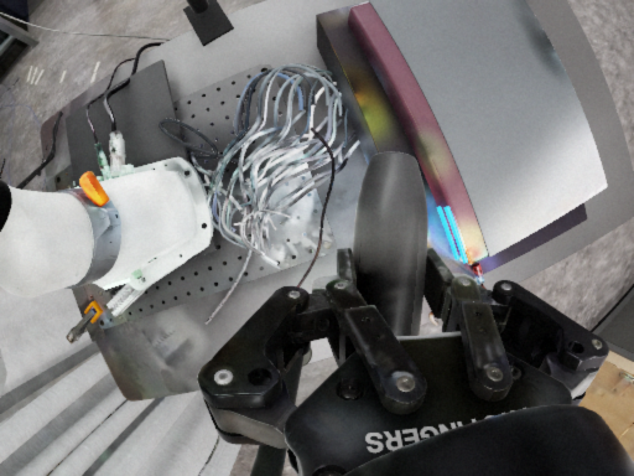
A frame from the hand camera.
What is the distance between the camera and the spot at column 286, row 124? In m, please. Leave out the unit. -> 0.410
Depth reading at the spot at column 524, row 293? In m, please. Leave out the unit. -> 0.109
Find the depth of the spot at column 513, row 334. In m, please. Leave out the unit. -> 0.115
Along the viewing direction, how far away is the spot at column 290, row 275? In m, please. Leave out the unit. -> 0.468
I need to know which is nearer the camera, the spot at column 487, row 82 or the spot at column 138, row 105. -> spot at column 487, row 82
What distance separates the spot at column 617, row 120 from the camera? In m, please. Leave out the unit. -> 0.432
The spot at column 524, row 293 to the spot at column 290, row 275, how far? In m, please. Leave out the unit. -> 0.382
